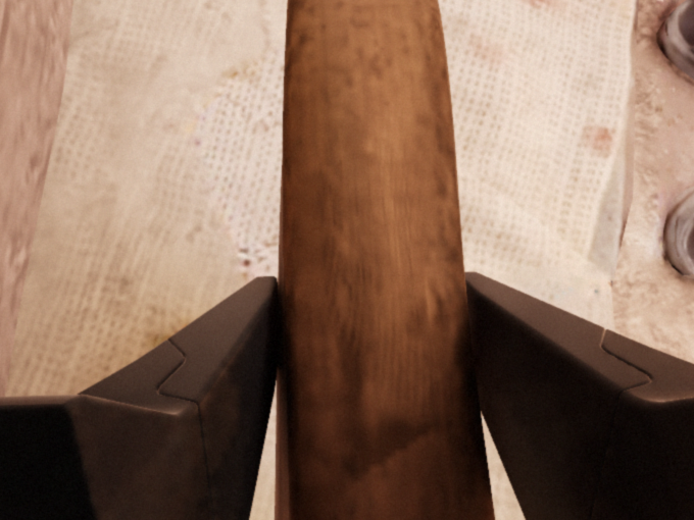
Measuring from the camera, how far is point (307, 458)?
8.0cm

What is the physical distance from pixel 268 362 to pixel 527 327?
0.140 ft

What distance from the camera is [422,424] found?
0.085m

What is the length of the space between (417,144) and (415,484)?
2.27 inches

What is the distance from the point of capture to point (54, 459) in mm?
34

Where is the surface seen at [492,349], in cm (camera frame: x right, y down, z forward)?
(2.4, 1.5, 8.9)

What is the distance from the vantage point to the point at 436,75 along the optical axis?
0.102 m

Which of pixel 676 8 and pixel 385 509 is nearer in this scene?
pixel 385 509

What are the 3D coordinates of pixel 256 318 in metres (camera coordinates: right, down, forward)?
(-0.014, 0.009, 0.082)

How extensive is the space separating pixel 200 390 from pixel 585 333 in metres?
0.052

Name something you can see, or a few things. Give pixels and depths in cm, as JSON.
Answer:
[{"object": "flat brown wooden stick", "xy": [380, 235], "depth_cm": 9.2}]

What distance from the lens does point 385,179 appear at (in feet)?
0.311

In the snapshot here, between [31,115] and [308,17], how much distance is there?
0.766 ft

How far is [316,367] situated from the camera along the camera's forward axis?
84 mm

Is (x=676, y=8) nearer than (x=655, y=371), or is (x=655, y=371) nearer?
(x=655, y=371)

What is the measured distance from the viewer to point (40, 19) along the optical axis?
0.898ft

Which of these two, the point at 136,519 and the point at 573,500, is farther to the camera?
the point at 573,500

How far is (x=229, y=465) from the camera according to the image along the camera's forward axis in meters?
0.069
